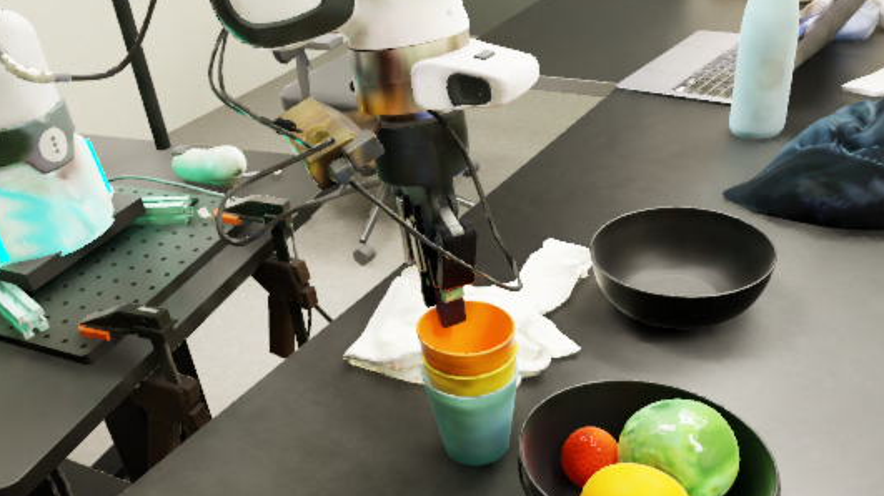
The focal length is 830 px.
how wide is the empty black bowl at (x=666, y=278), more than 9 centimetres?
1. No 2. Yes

2.

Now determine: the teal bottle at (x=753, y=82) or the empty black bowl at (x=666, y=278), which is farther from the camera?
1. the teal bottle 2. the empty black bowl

1.

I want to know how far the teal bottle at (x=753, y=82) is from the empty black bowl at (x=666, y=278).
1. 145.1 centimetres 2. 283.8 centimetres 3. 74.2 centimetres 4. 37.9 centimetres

4.

